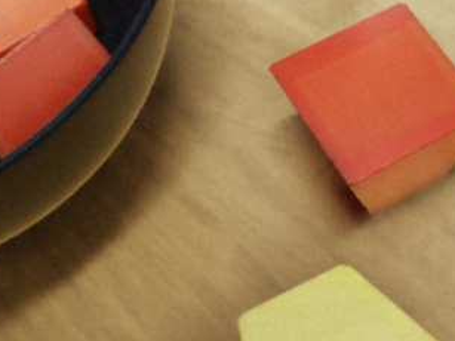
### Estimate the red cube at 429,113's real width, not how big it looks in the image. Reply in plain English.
The red cube at 429,113 has a width of 0.041 meters.

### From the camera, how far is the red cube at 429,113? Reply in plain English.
Along the camera's viewing axis, the red cube at 429,113 is 0.191 meters out.

